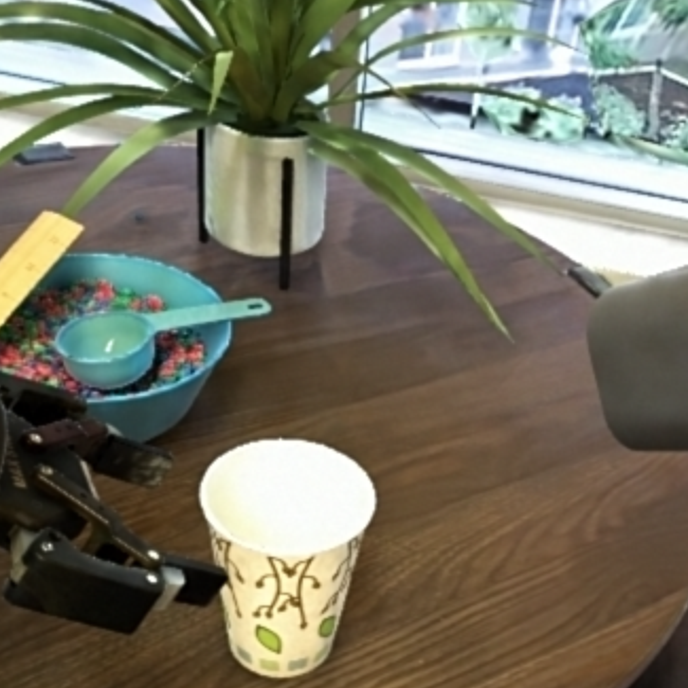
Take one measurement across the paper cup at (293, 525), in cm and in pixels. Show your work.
Actual size ≈ 12.8 cm
Edges: (276, 440), (321, 662)
Size in pixels = √((321 - 276)² + (662 - 440)²) = 227 px
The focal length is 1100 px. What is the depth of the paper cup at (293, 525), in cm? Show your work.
Distance = focal length × actual size / size in pixels = 1100 × 12.8 / 227 = 62.0 cm
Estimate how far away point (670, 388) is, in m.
0.176
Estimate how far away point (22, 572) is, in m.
0.442
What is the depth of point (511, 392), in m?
0.863
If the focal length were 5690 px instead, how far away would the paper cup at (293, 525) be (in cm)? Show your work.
Distance = focal length × actual size / size in pixels = 5690 × 12.8 / 227 = 320.8 cm
